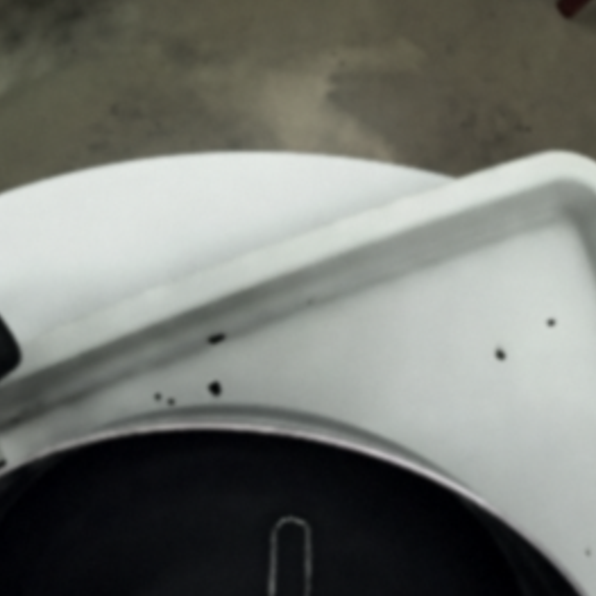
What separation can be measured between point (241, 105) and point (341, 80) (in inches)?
6.67

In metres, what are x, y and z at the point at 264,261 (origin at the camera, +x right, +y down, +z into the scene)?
(-0.012, -0.013, 0.218)

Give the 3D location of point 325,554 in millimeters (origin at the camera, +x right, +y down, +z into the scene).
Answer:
(11, 100, 229)

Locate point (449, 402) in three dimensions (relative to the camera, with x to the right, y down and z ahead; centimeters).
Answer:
(6.0, 4.0, 23.8)

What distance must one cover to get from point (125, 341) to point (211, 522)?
0.260ft

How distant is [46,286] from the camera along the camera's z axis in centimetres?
24.7

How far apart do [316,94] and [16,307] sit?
2.748 feet

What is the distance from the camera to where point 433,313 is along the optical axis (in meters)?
0.242

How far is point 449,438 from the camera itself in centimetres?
23.6

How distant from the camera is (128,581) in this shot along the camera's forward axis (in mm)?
227

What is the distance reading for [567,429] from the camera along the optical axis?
0.778ft

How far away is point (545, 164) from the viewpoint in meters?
0.225

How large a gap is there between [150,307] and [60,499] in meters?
0.086

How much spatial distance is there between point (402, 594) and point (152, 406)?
0.126 metres

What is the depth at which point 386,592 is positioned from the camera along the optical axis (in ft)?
0.746

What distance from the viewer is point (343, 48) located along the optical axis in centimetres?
100.8

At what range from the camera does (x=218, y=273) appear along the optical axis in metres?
0.217
